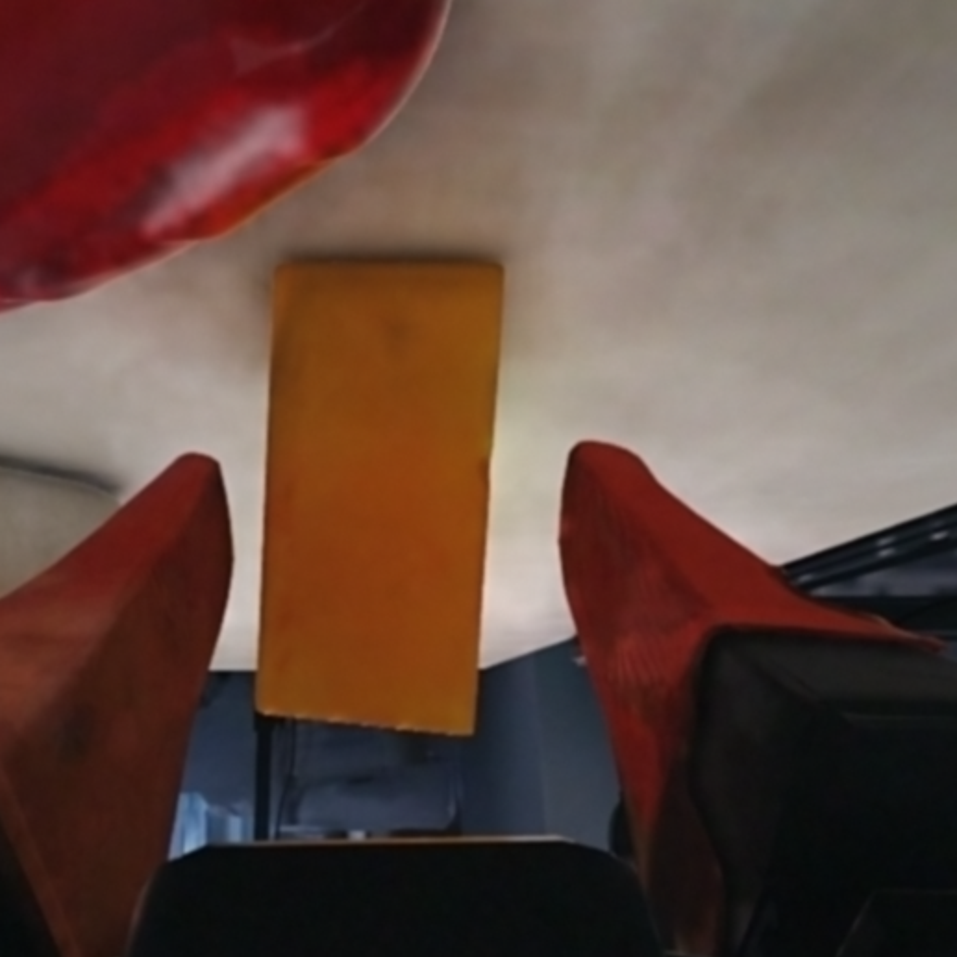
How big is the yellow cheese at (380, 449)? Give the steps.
True span ≈ 7.0 cm
Endpoints: (369, 725), (389, 263)
Span in pixels = √((389 − 369)² + (725 − 263)²) = 462 px
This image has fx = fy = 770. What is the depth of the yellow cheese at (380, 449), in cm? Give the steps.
Distance from the camera = focal length × true span / span in pixels = 770 × 7.0 / 462 = 11.7 cm
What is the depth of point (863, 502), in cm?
25.2
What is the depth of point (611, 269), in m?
0.120
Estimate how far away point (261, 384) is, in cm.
15.9
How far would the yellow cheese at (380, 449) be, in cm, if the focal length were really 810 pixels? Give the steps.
Distance from the camera = focal length × true span / span in pixels = 810 × 7.0 / 462 = 12.3 cm
